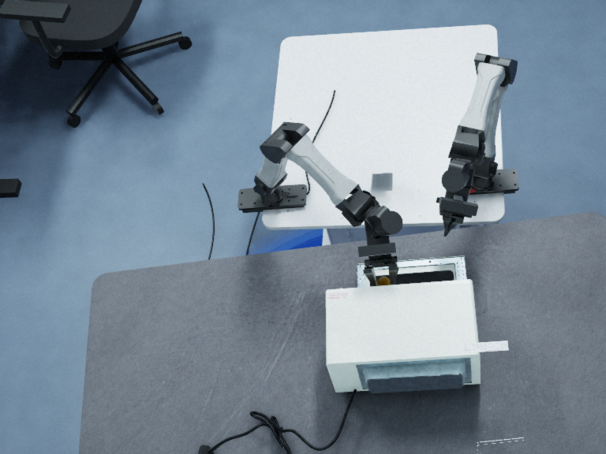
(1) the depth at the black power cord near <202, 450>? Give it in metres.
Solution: approximately 2.42 m
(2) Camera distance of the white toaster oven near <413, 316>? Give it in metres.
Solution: approximately 2.33 m
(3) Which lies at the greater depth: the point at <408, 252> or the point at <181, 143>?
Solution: the point at <181, 143>
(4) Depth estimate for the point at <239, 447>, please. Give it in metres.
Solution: approximately 2.44 m
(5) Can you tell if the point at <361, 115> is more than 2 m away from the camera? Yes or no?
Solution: yes
